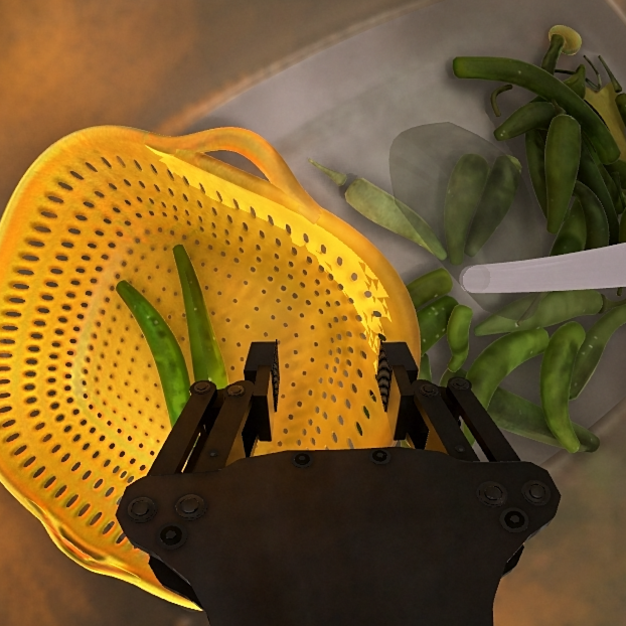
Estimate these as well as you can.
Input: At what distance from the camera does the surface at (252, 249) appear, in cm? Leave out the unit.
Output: 21
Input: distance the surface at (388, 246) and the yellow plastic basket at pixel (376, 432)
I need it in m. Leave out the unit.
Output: 0.12
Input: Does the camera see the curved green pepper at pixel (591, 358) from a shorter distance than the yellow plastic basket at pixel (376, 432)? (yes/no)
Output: no
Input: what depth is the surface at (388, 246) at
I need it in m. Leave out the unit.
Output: 0.23
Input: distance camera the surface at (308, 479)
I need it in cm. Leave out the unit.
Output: 7
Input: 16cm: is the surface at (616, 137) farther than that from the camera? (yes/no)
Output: yes
